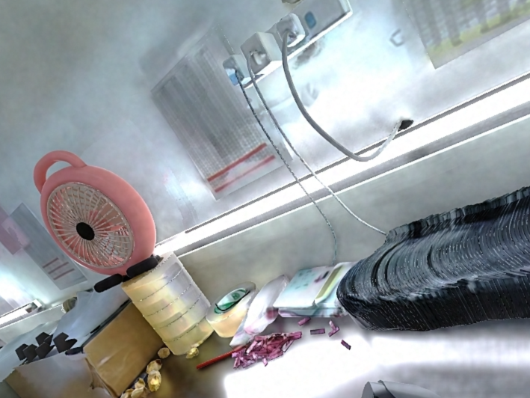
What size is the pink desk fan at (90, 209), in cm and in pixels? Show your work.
Real span ≈ 28.4 cm
Opposite edges: (45, 154), (142, 273)
Span in pixels = sqrt((142 - 45)^2 + (273 - 154)^2) = 154 px
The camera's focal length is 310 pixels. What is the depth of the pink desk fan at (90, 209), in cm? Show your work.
Distance from the camera = focal length * real span / span in pixels = 310 * 28.4 / 154 = 57.2 cm
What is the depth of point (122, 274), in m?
0.655
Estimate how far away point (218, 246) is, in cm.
71.0
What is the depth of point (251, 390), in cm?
46.3
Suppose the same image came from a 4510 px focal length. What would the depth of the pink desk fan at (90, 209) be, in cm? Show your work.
Distance from the camera = focal length * real span / span in pixels = 4510 * 28.4 / 154 = 831.7 cm
